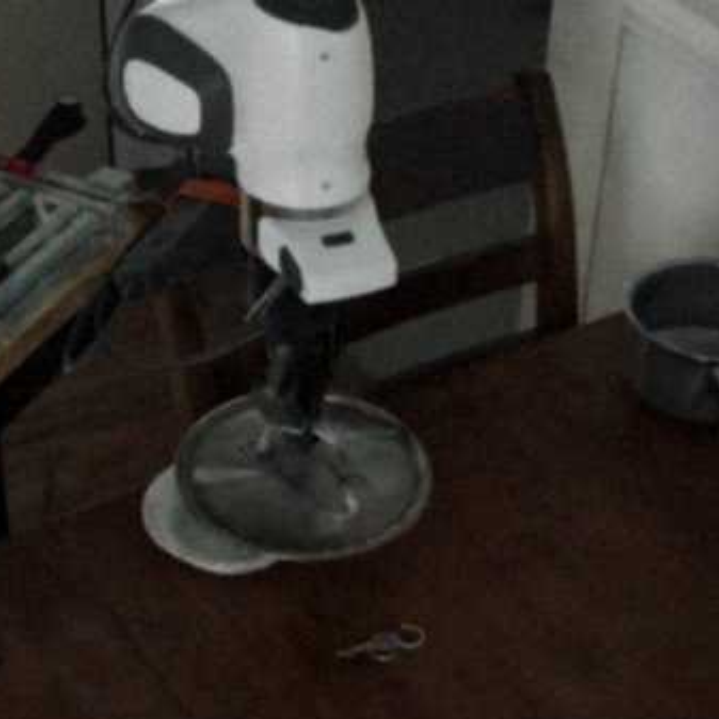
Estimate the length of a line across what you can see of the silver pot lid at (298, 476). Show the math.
Actual span ≈ 19.0 cm
Endpoints: (174, 476), (430, 476)
Apparent span = 430 - 174 = 256 px
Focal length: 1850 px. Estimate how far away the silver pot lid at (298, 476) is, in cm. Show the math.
Distance = focal length × actual span / apparent span = 1850 × 19.0 / 256 = 137.3 cm
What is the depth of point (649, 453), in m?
1.533
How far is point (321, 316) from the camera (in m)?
1.249
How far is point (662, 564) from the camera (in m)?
1.431
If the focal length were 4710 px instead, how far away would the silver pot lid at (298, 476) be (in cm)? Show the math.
Distance = focal length × actual span / apparent span = 4710 × 19.0 / 256 = 349.6 cm
